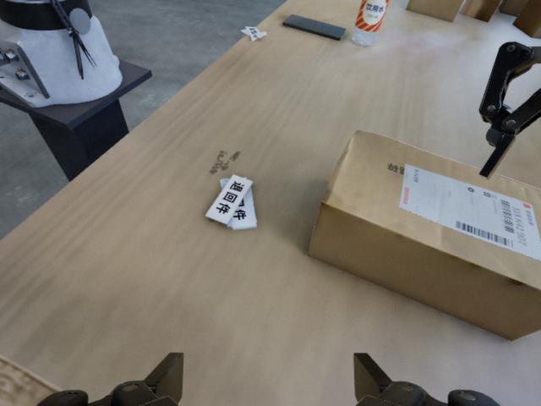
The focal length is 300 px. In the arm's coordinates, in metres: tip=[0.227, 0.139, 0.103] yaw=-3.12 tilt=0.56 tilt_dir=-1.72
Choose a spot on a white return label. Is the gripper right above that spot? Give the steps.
White return label: at (227, 194)
Where the gripper would land: (253, 395)
Gap right in the picture ≈ -0.043 m
Gap up in the picture ≈ 0.224 m
Picture right, in the arm's axes = (cos(yaw), sin(yaw)) = (cos(-3.12), sin(-3.12)) = (-1.000, -0.022)
Picture up, in the arm's axes = (-sin(yaw), cos(yaw)) = (0.022, -1.000)
Move = gap right × picture right + gap up × picture up = -0.043 × (-1.000, -0.022) + 0.224 × (0.022, -1.000) = (0.048, -0.223) m
Goal = tip + move = (0.227, 0.139) + (0.048, -0.223) = (0.275, -0.084) m
Distance to move = √(0.048² + (-0.223)²) = 0.228 m
Lined up (within 0.02 m)? 0.228 ≥ 0.02, so no
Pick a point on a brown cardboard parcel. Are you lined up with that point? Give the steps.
Brown cardboard parcel: at (390, 227)
Where the gripper would land: (253, 395)
Gap right in the picture ≈ 0.116 m
Gap up in the picture ≈ 0.123 m
Picture right, in the arm's axes = (cos(yaw), sin(yaw)) = (cos(-3.12), sin(-3.12)) = (-1.000, -0.022)
Picture up, in the arm's axes = (-sin(yaw), cos(yaw)) = (0.022, -1.000)
Move = gap right × picture right + gap up × picture up = 0.116 × (-1.000, -0.022) + 0.123 × (0.022, -1.000) = (-0.113, -0.126) m
Goal = tip + move = (0.227, 0.139) + (-0.113, -0.126) = (0.114, 0.013) m
Distance to move = √((-0.113)² + (-0.126)²) = 0.169 m
Lined up (within 0.02 m)? 0.169 ≥ 0.02, so no
